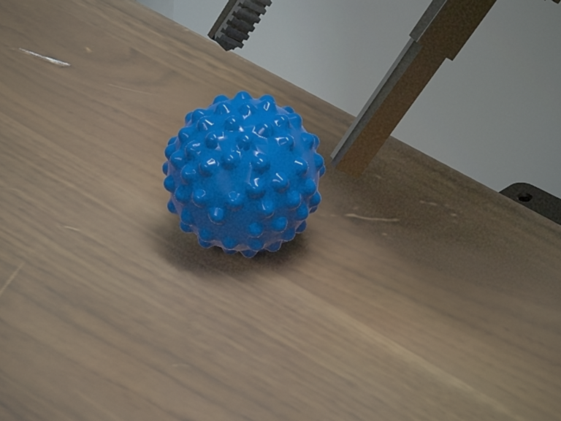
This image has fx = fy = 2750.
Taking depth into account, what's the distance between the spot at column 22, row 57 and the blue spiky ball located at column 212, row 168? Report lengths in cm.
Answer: I'd say 18.3 cm.
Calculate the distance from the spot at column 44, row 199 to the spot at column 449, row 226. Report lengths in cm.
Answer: Roughly 16.0 cm in a straight line.
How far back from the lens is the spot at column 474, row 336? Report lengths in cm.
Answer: Maybe 101.8 cm.
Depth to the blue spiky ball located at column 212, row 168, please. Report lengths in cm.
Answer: That's 102.3 cm.
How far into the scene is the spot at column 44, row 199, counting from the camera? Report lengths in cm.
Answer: Maybe 108.4 cm.
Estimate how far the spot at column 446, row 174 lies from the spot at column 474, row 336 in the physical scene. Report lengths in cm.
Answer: The distance is about 11.3 cm.
